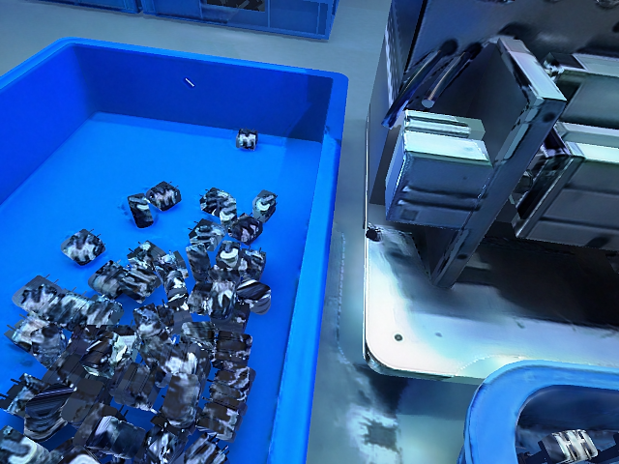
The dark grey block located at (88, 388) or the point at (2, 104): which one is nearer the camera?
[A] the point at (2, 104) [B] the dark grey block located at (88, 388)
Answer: [B]
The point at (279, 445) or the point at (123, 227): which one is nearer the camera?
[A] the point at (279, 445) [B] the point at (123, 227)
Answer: [A]
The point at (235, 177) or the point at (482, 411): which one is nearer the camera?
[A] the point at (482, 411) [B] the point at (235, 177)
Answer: [A]
